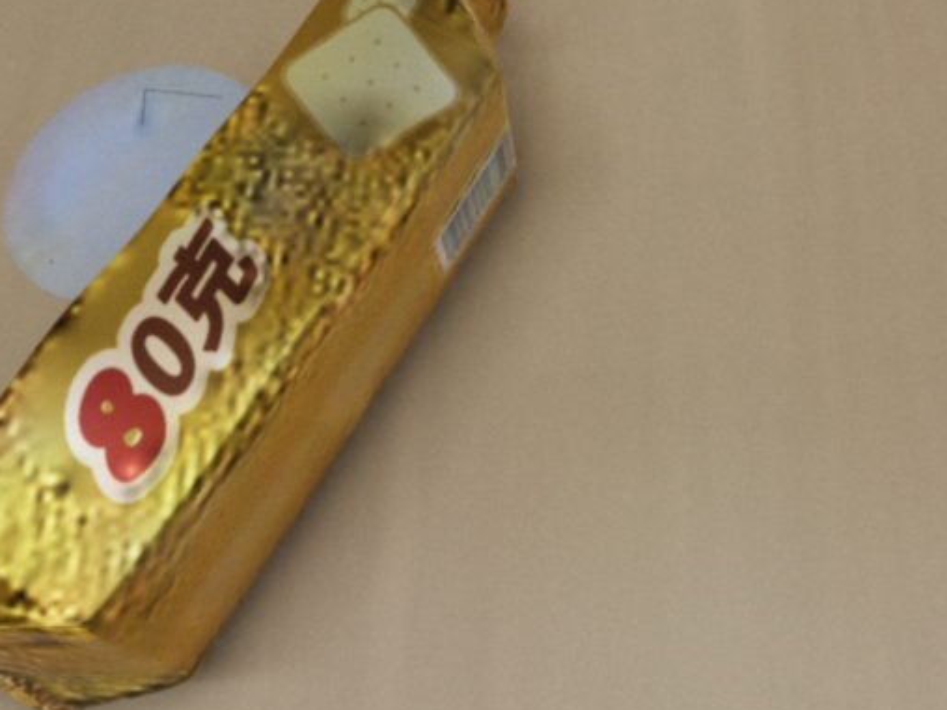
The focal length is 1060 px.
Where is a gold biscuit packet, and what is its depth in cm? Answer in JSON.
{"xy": [19, 576], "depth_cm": 18.8}
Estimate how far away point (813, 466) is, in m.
0.235
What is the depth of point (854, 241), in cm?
26.0
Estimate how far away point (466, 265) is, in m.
0.271
